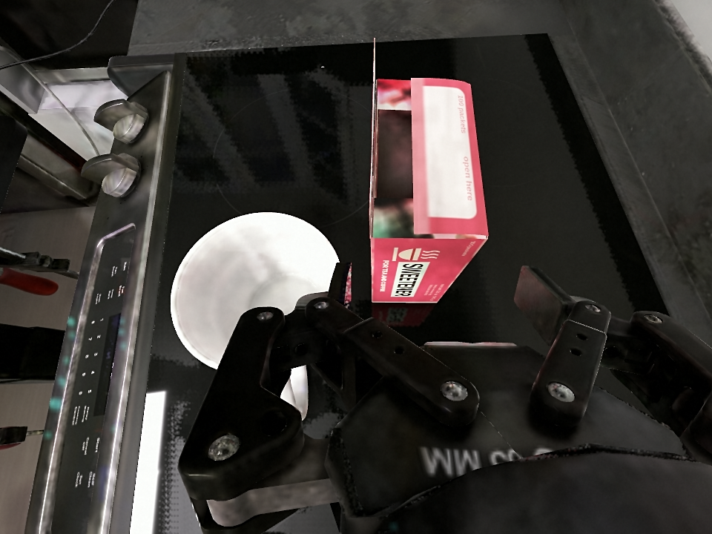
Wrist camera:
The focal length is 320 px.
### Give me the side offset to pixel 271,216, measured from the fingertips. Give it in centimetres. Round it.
11 cm to the left

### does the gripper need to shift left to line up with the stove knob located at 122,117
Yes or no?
Yes

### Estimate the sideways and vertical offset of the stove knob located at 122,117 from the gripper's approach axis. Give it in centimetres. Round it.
33 cm to the left, 7 cm up

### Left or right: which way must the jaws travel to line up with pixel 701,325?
Right

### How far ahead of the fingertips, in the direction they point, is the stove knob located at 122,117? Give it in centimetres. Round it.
Approximately 28 cm

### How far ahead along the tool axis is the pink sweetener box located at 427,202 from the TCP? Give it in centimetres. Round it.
Approximately 3 cm

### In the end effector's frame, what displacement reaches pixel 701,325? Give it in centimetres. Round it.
31 cm to the right, 12 cm down, 11 cm forward

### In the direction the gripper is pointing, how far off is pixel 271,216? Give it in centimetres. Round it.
Approximately 9 cm

